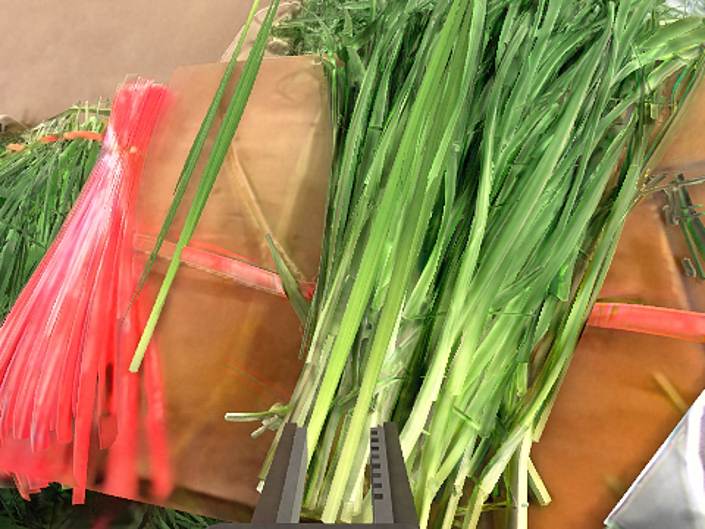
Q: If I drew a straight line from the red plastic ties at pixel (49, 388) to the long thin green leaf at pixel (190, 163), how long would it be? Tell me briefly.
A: 0.203 m or so.
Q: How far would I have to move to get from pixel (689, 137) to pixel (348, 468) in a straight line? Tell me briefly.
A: Looks like 0.290 m.
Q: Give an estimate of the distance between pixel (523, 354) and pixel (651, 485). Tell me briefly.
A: roughly 0.080 m
